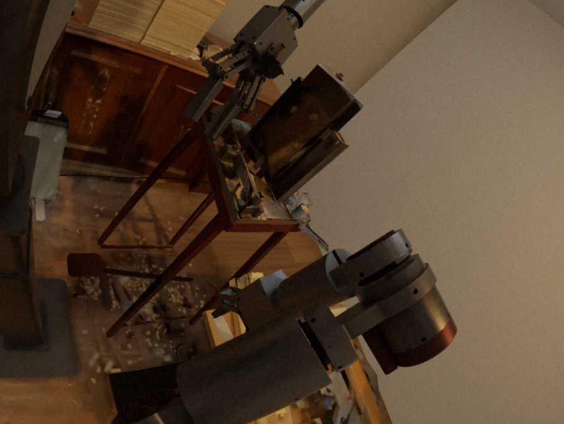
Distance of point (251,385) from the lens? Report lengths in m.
It's 0.177 meters away.
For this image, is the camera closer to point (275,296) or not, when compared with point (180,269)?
yes
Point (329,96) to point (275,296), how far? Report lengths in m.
Around 0.426 meters.
